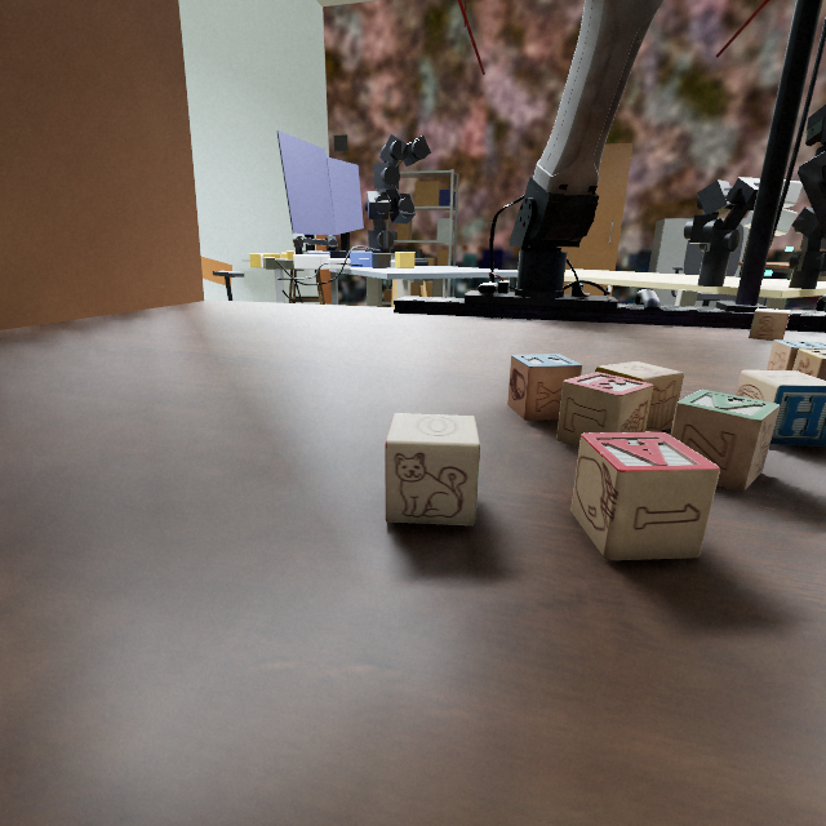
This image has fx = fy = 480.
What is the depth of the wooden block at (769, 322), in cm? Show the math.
Real size ≈ 3.3 cm
Edge pixels: (768, 340), (771, 308)
Size in the image = √((771 - 768)² + (340 - 308)²) = 32 px
Depth = focal length × real size / size in the image = 480 × 3.3 / 32 = 49.5 cm
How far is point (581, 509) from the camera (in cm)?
15.9
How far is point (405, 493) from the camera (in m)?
0.155
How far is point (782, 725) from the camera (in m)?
0.094
